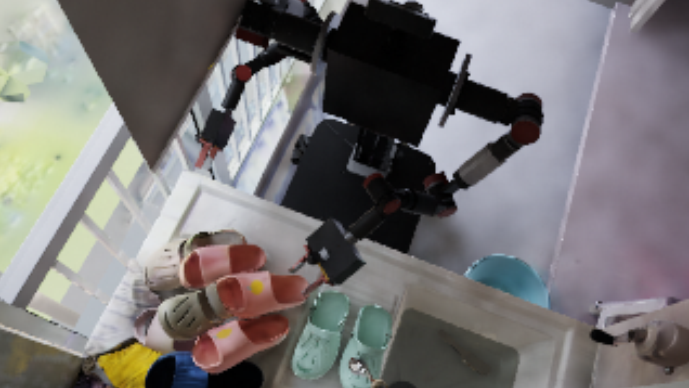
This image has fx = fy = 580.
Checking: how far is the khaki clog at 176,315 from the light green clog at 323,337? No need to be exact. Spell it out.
Thirty-six centimetres
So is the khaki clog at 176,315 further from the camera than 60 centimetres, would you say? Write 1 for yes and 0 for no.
1
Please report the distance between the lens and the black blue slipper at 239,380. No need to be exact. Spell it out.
One hundred forty-four centimetres
